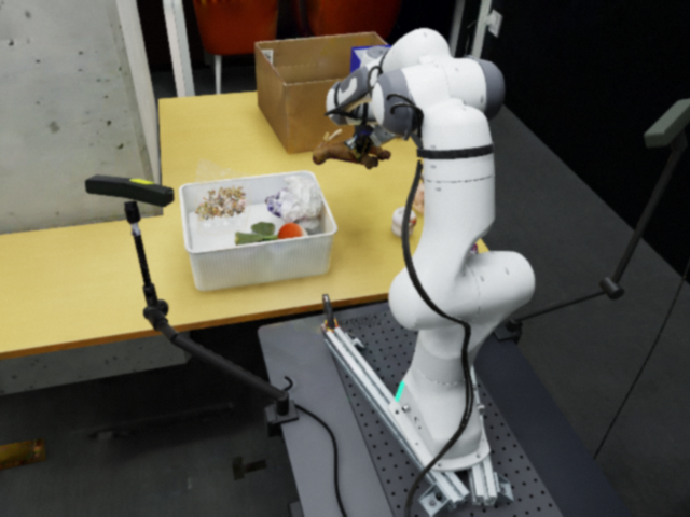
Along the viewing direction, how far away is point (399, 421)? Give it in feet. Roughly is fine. approx. 4ft
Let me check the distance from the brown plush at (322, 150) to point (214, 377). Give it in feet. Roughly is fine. approx. 3ft
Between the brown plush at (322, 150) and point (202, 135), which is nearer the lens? the brown plush at (322, 150)
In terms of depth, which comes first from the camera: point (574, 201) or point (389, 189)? point (389, 189)
